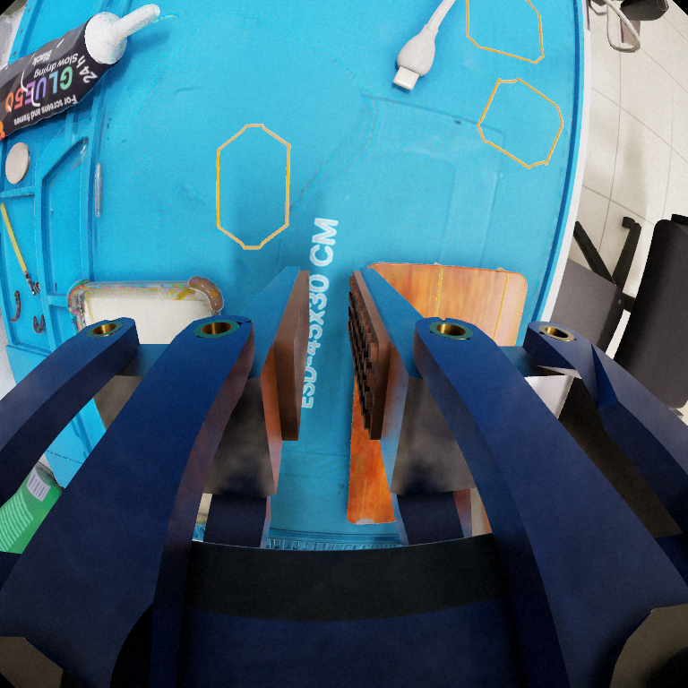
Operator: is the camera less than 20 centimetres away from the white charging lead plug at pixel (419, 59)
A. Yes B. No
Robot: A
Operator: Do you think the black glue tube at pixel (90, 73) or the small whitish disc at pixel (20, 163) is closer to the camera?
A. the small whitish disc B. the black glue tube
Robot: B
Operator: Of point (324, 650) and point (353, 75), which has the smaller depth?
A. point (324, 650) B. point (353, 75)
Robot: A
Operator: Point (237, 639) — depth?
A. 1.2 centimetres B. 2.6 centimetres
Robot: A
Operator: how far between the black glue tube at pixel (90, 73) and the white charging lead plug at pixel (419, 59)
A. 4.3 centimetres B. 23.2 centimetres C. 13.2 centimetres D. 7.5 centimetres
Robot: C
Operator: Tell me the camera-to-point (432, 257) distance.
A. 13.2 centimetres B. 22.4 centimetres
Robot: A
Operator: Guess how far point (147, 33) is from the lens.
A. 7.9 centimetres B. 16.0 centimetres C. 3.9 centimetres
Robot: A
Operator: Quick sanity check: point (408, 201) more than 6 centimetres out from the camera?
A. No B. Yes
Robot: B
